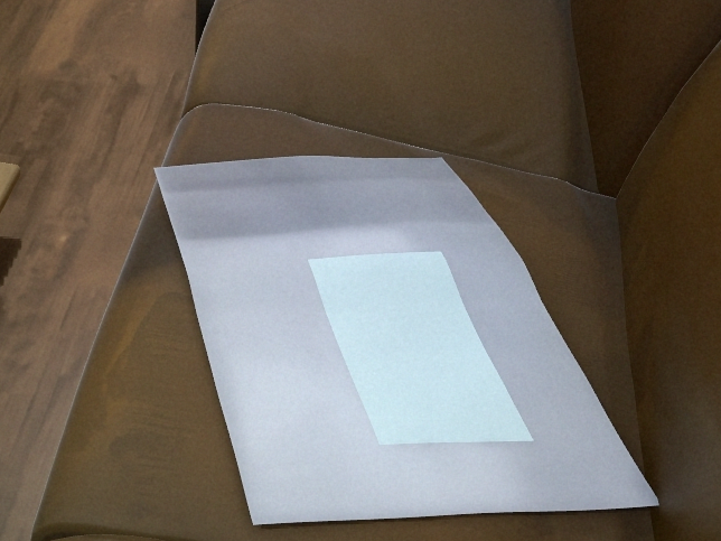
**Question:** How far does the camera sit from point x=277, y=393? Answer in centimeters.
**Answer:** Approx. 88 centimeters

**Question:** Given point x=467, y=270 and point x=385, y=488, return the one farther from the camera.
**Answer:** Point x=467, y=270

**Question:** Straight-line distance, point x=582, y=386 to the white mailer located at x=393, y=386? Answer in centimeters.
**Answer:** Approx. 19 centimeters

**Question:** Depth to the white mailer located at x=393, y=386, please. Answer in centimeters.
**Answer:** Approx. 91 centimeters

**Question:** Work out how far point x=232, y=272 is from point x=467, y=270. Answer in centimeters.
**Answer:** Approx. 24 centimeters

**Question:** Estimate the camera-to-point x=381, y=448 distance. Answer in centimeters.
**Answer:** Approx. 86 centimeters

